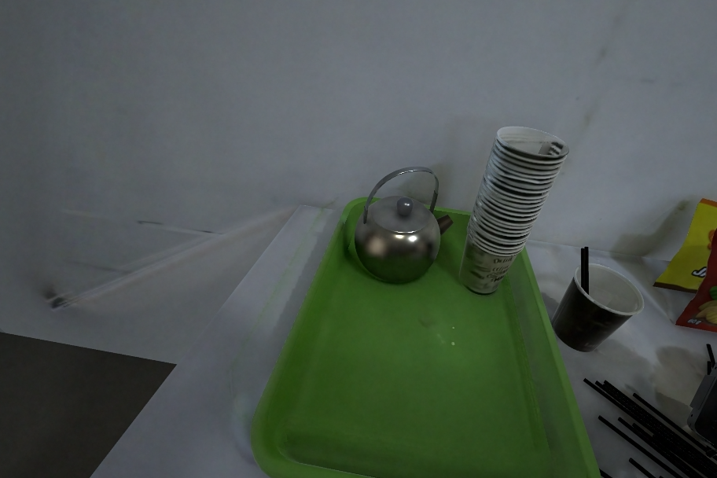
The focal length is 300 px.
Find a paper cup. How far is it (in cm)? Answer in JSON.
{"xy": [605, 313], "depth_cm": 31.9}
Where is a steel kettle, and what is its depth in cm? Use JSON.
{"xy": [387, 263], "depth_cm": 38.3}
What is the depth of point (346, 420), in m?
0.28
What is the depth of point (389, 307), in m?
0.39
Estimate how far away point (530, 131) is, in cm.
34.1
